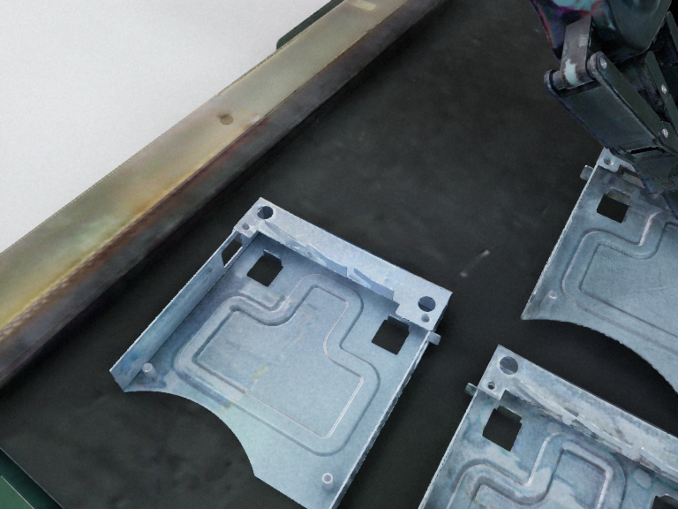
From the viewpoint of this photo, the silver metal accessory at pixel 331,397 is 27.3 centimeters away.
Of the pair the spot at pixel 361,11 and the spot at pixel 26,464, the one farther out is the spot at pixel 361,11.
From the lens, the spot at pixel 650,429 is about 24.6 centimeters away.
